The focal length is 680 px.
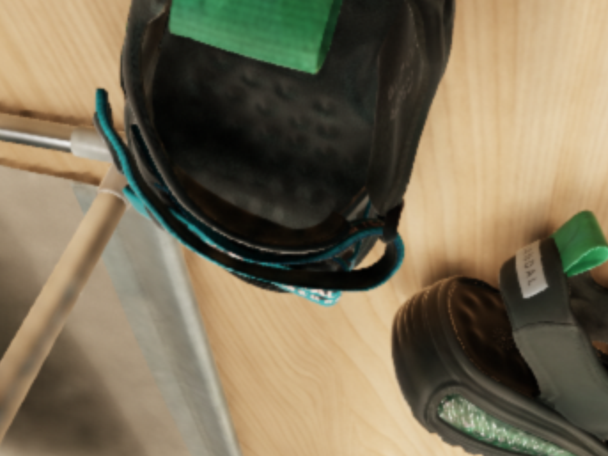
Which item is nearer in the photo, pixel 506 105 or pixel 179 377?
pixel 506 105

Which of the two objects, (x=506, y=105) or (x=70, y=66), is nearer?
(x=506, y=105)

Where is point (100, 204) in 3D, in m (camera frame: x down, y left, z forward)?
(-0.007, 0.064, 0.234)

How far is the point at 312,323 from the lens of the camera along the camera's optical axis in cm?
33.4

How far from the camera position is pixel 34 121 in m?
0.260

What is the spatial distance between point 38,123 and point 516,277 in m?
0.175

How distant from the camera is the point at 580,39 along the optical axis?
0.182m

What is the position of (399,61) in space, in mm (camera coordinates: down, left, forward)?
(-38, -22, 156)

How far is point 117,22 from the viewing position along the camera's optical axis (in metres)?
0.223

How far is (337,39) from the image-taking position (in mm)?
175

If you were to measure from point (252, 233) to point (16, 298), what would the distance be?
257 millimetres

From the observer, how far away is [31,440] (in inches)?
22.11

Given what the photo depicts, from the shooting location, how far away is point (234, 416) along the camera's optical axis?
446 millimetres

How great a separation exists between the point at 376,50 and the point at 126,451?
452mm

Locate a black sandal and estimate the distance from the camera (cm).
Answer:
(447, 353), 23.3 cm

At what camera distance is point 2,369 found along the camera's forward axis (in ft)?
0.647

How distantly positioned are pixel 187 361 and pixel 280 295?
8.6 centimetres
